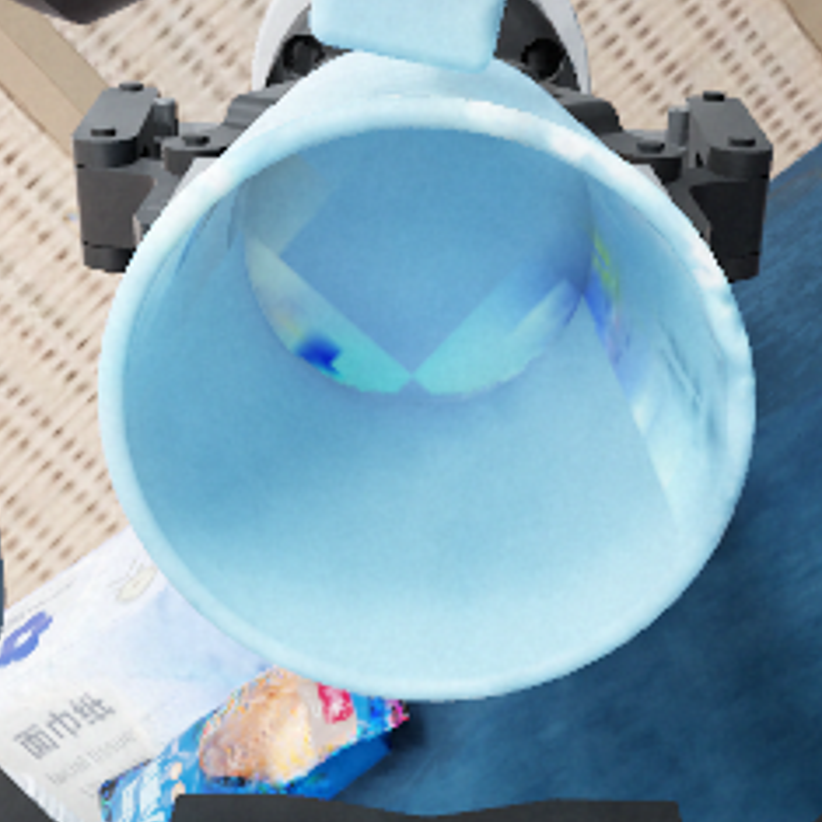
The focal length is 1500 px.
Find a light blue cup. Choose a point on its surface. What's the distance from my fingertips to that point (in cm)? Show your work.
Where the fingertips would meet: at (425, 505), depth: about 15.5 cm
Light blue cup: at (400, 390), depth: about 27.6 cm
Forward = object depth - fingertip depth = 27.6 - 15.5 = 12.1 cm
Right of the fingertips: about -0.4 cm
Down from the fingertips: about -2.8 cm
Straight-line distance = sqrt(forward^2 + right^2 + down^2) = sqrt(12.1^2 + (-0.4)^2 + (-2.8)^2) = 12.4 cm
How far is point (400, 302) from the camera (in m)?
0.269
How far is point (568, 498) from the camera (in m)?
0.224
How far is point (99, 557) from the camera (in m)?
0.758
